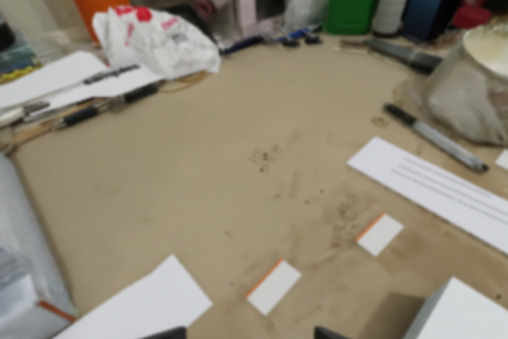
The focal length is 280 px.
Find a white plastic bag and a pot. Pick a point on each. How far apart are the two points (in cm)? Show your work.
White plastic bag: pixel (139, 26), depth ≈ 37.3 cm
Pot: pixel (482, 96), depth ≈ 26.9 cm
Gap across the image ≈ 39.7 cm
Depth gap = 37.3 - 26.9 = 10.4 cm
Total distance = sqrt(gap across the image^2 + depth gap^2) = sqrt(39.7^2 + 10.4^2) = 41.0 cm
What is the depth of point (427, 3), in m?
0.410
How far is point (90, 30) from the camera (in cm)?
45.3
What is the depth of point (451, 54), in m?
0.303
